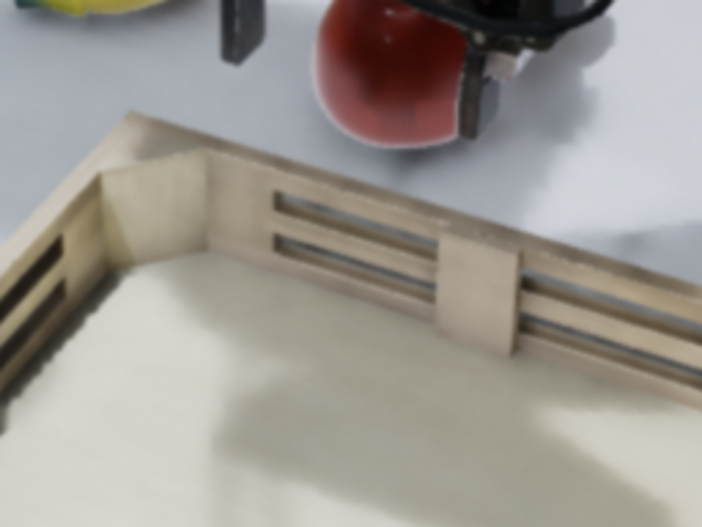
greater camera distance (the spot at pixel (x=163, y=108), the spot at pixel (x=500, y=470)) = the spot at pixel (x=163, y=108)
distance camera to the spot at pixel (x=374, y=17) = 1035 mm
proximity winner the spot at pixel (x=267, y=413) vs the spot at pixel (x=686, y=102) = the spot at pixel (x=267, y=413)
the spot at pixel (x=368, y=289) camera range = 983 mm
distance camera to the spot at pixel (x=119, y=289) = 991 mm
